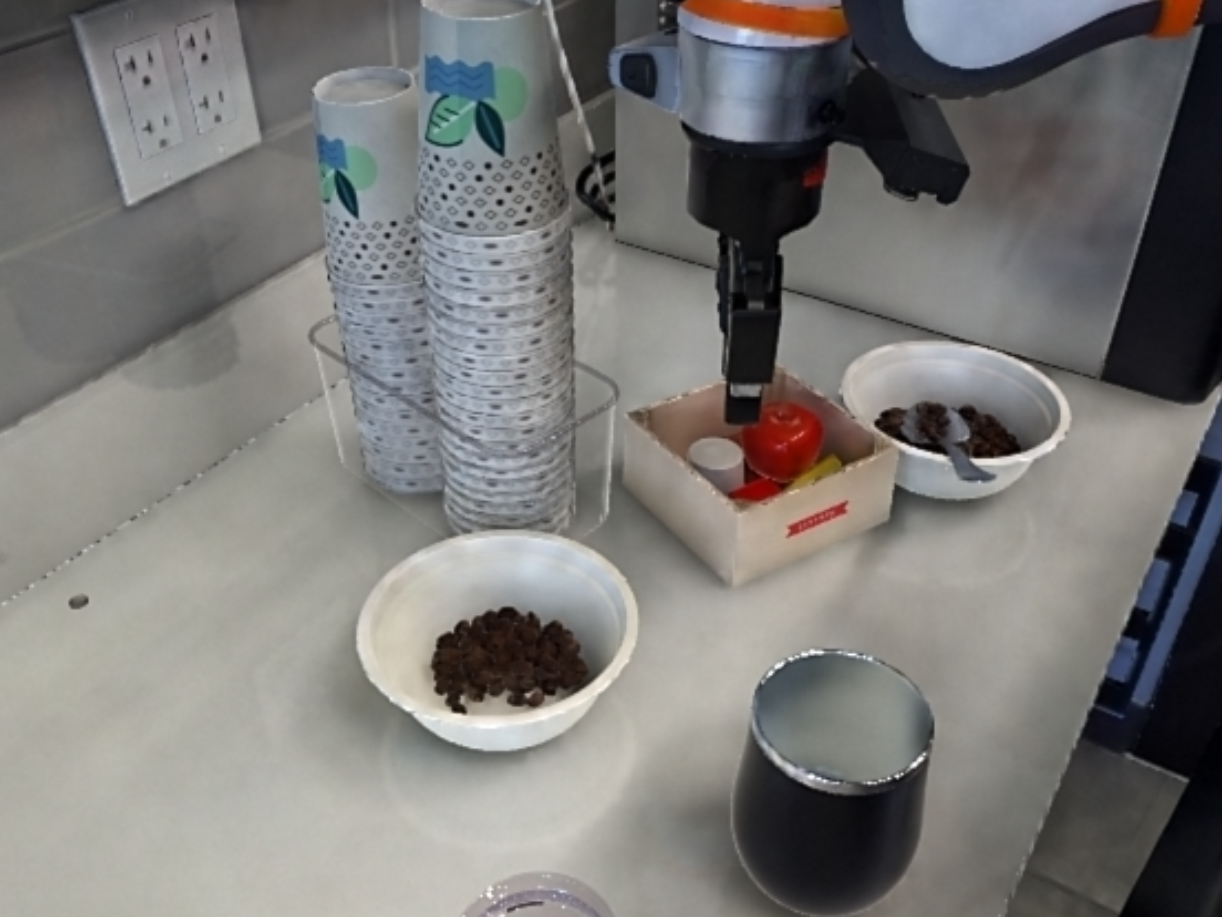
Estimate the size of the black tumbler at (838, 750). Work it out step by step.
Physical size ≈ 12.1 cm
Endpoints: (806, 914), (858, 653)
Apparent size = √((858 − 806)² + (914 − 653)²) = 266 px
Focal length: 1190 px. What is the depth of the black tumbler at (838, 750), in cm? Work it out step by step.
Distance = focal length × physical size / apparent size = 1190 × 12.1 / 266 = 54.1 cm
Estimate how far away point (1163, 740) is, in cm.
174.3
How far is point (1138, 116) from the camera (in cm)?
82.0
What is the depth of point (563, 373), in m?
0.715
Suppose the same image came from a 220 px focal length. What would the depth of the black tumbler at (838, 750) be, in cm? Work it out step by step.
Distance = focal length × physical size / apparent size = 220 × 12.1 / 266 = 10.0 cm
